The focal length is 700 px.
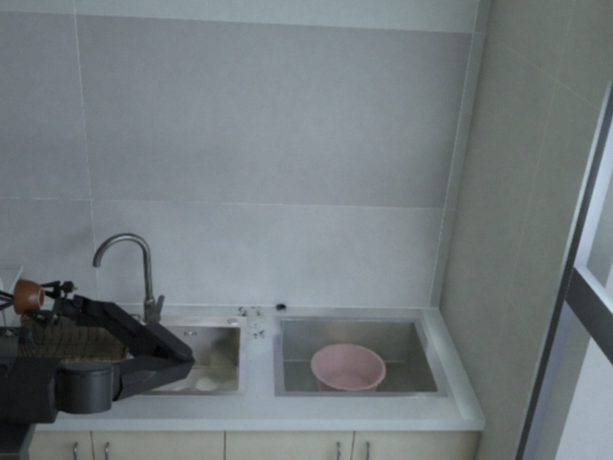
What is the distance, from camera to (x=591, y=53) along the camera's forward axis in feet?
4.90

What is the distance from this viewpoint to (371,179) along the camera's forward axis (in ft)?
7.76

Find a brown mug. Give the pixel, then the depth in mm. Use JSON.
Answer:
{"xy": [29, 290], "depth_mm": 2021}

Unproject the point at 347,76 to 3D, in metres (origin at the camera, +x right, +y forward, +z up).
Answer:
(0.128, 2.200, 0.484)

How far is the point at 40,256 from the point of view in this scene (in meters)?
2.41

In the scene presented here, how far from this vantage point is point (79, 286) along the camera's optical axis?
8.123ft

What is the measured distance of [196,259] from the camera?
96.78 inches

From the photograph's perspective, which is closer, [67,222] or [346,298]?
[67,222]

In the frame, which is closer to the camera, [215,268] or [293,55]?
[293,55]

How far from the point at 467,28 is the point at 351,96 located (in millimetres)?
409

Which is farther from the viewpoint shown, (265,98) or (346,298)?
(346,298)

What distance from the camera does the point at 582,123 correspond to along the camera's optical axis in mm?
1524

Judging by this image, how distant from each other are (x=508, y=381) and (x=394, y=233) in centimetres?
72.3

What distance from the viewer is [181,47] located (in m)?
2.12

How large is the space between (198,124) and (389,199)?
69.6 cm

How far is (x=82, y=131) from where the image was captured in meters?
2.22

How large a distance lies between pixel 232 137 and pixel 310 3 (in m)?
0.49

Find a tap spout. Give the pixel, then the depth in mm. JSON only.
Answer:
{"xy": [109, 242], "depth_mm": 2204}

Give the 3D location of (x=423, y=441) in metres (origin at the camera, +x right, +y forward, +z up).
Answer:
(0.357, 2.133, -0.648)
